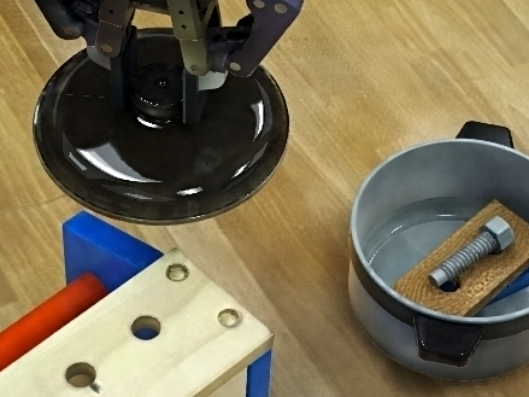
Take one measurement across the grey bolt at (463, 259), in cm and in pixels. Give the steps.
Actual size: about 5.4 cm
Opposite edges: (431, 283), (509, 225)
Apparent size = sqrt((509 - 431)^2 + (283 - 225)^2) = 97 px
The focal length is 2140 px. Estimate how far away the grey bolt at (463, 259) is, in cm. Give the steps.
Distance = focal length * actual size / apparent size = 2140 * 5.4 / 97 = 119.1 cm
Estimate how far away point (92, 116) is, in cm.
102.4
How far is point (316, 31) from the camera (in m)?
1.309
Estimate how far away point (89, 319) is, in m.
1.014
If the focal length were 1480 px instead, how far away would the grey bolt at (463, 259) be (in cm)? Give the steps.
Distance = focal length * actual size / apparent size = 1480 * 5.4 / 97 = 82.4 cm
